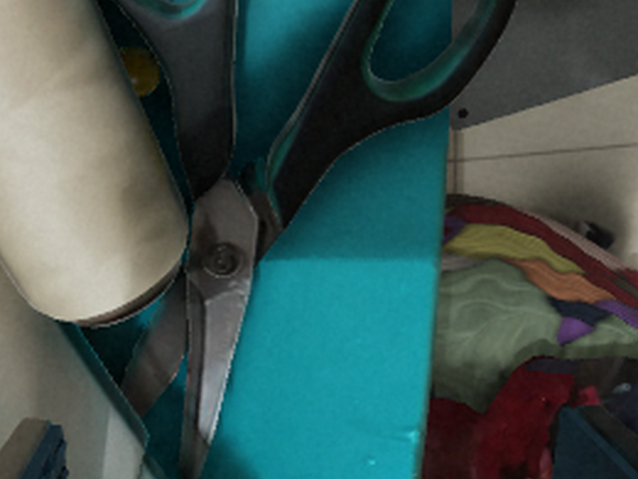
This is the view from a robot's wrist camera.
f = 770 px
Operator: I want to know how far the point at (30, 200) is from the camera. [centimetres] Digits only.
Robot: 16.2
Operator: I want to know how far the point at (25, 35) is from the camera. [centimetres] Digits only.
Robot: 14.8
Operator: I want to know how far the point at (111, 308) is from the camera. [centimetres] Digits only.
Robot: 18.1
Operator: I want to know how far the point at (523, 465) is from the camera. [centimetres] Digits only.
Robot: 81.9
